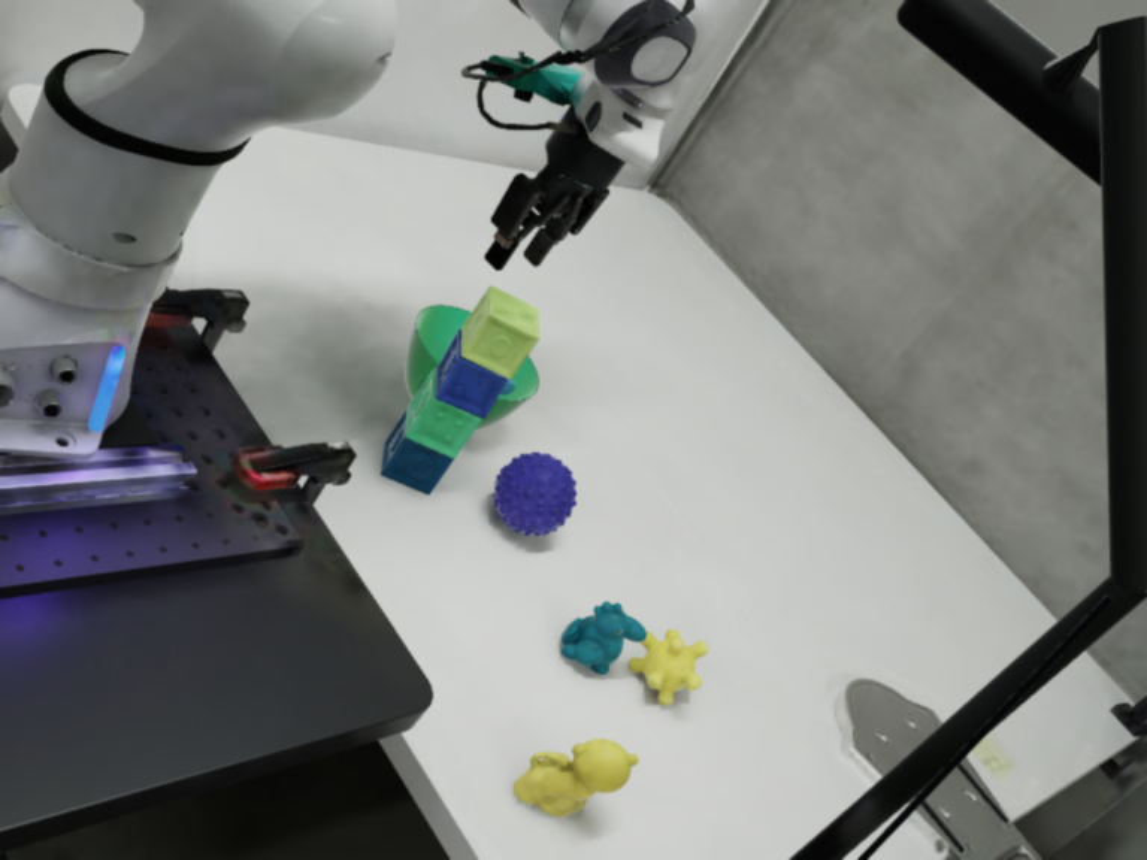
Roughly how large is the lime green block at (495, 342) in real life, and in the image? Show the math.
Real span ≈ 7.5 cm
Edge pixels: (483, 367), (517, 298)
Span in the image = √((517 − 483)² + (367 − 298)²) = 77 px
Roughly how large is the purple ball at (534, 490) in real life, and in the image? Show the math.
Real span ≈ 8.4 cm
Edge pixels: (534, 452), (534, 536)
Span in the image = 536 − 452 = 84 px
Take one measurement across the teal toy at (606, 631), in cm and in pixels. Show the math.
Real span ≈ 6.3 cm
Edge pixels: (575, 659), (625, 615)
Span in the image = √((625 − 575)² + (659 − 615)²) = 67 px
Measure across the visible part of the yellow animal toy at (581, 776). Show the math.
Real span ≈ 10.2 cm
Edge pixels: (515, 793), (637, 763)
Span in the image = √((637 − 515)² + (793 − 763)²) = 126 px
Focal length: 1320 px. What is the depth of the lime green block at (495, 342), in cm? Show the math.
Depth = focal length × real span ÷ span in the image = 1320 × 7.5 ÷ 77 = 128.6 cm
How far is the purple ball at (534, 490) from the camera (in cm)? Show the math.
Depth = focal length × real span ÷ span in the image = 1320 × 8.4 ÷ 84 = 132.0 cm
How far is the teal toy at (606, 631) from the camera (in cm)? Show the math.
Depth = focal length × real span ÷ span in the image = 1320 × 6.3 ÷ 67 = 124.1 cm
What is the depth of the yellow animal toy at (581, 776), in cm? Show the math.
Depth = focal length × real span ÷ span in the image = 1320 × 10.2 ÷ 126 = 106.9 cm
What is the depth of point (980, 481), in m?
2.02
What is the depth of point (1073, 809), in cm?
194.0
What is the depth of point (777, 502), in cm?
173.6
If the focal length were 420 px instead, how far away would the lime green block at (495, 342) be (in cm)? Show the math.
Depth = focal length × real span ÷ span in the image = 420 × 7.5 ÷ 77 = 40.9 cm
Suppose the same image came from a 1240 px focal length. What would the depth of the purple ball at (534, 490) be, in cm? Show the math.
Depth = focal length × real span ÷ span in the image = 1240 × 8.4 ÷ 84 = 124.0 cm
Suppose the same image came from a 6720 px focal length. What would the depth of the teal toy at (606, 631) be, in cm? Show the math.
Depth = focal length × real span ÷ span in the image = 6720 × 6.3 ÷ 67 = 631.9 cm
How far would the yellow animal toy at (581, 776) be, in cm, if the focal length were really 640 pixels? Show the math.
Depth = focal length × real span ÷ span in the image = 640 × 10.2 ÷ 126 = 51.8 cm
